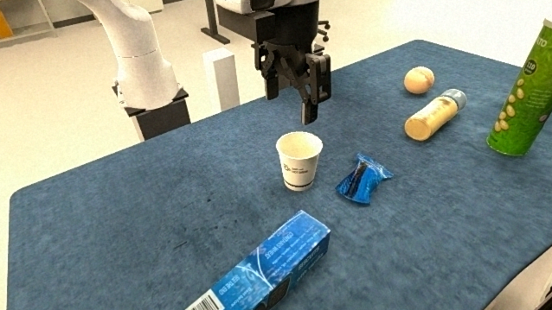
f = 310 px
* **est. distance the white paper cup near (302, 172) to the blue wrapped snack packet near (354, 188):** 0.095 meters.
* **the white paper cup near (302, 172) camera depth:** 0.523 meters.
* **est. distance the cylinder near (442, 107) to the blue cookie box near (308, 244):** 0.443 meters.
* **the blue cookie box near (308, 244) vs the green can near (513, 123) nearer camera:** The blue cookie box.
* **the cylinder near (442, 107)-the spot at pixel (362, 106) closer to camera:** The cylinder near (442, 107).
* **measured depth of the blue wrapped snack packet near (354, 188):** 0.540 meters.
